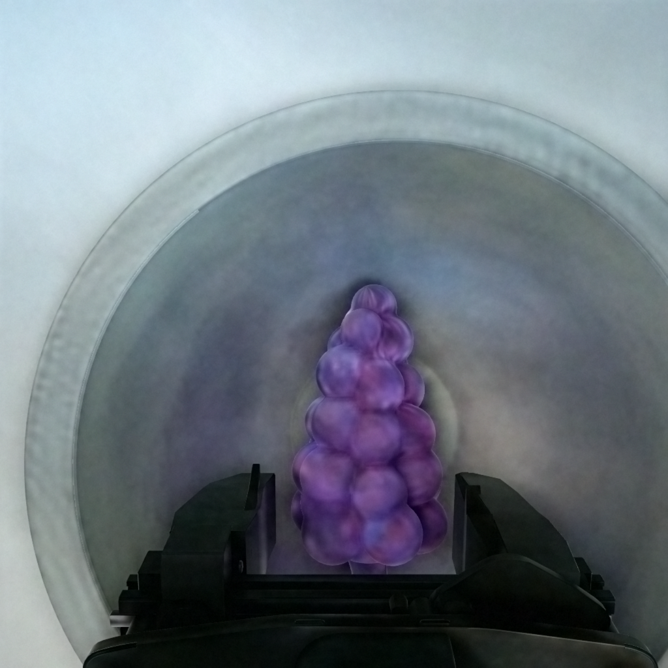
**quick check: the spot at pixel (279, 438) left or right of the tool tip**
Left, no doubt.

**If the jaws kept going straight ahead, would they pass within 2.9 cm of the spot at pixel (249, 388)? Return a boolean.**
false

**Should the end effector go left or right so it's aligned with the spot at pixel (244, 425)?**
Left!

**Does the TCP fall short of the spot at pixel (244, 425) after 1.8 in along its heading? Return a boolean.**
false

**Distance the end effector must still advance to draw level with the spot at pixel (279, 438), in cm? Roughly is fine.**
Approx. 3 cm.

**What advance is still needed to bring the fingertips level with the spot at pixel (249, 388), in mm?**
That'd be 25 mm.

